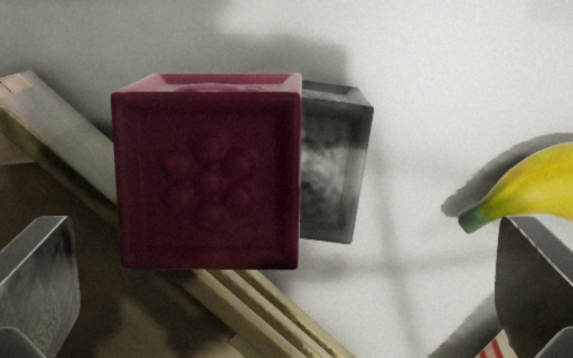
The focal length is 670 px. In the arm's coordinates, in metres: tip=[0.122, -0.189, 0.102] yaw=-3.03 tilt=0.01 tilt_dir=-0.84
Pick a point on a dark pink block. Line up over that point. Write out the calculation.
Dark pink block: pixel (214, 186)
Going straight down, the gripper lands at: (288, 184)
Gap right in the picture ~ -0.021 m
Gap up in the picture ~ -0.002 m
Picture right, in the arm's axes = (cos(yaw), sin(yaw)) = (cos(-3.03), sin(-3.03)) = (-0.994, -0.111)
Picture up, in the arm's axes = (-sin(yaw), cos(yaw)) = (0.111, -0.994)
Move = gap right * picture right + gap up * picture up = -0.021 * (-0.994, -0.111) + (-0.002) * (0.111, -0.994) = (0.021, 0.004) m
Target = tip + move = (0.122, -0.189) + (0.021, 0.004) = (0.143, -0.185) m
Distance to move = sqrt(0.021**2 + 0.004**2) = 0.021 m
Lined up to begin with (within 0.02 m)? 0.021 >= 0.02, so no
